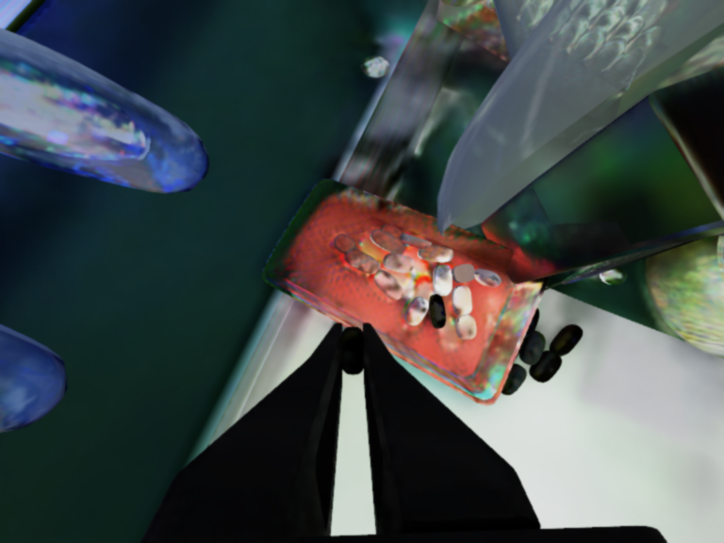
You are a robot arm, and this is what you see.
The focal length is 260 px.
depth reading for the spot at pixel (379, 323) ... 16.1 centimetres
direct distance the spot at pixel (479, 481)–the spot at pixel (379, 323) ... 12.2 centimetres
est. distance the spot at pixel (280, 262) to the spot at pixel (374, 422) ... 10.7 centimetres
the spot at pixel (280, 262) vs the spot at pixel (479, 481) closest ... The spot at pixel (479, 481)
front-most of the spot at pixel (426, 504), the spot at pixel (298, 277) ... The spot at pixel (426, 504)
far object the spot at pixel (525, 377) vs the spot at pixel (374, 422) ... The spot at pixel (525, 377)
